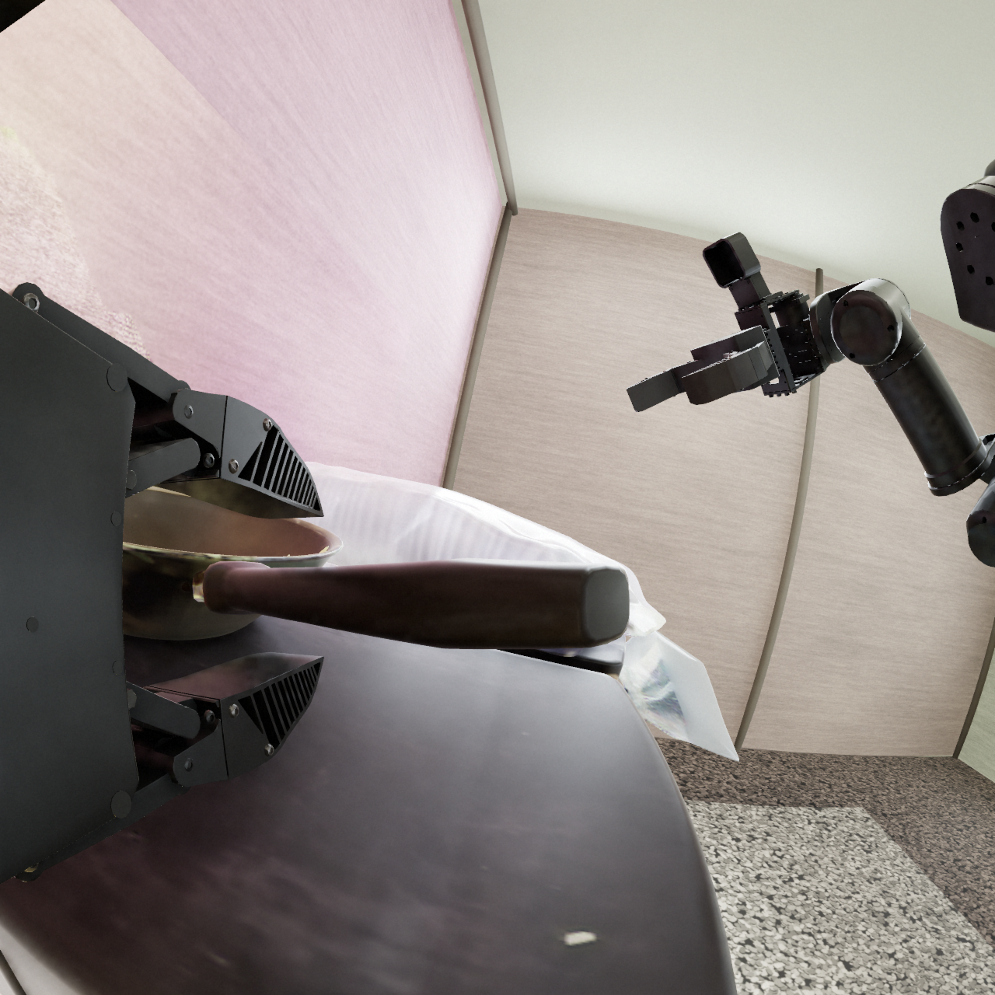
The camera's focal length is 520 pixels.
- lateral/vertical alignment correction for the point at (x=637, y=815)
- Right by 0.129 meters, then down by 0.099 meters
- I want to know the distance between the gripper fingertips and the point at (x=630, y=789).
- ~0.170 meters
- Is the gripper pointing at the point at (x=312, y=739) tightly enough, meaning within 0.028 meters? (Y/N)
- N
- how far ahead of the gripper tips is the point at (x=637, y=815) along its axis
- ~0.037 meters
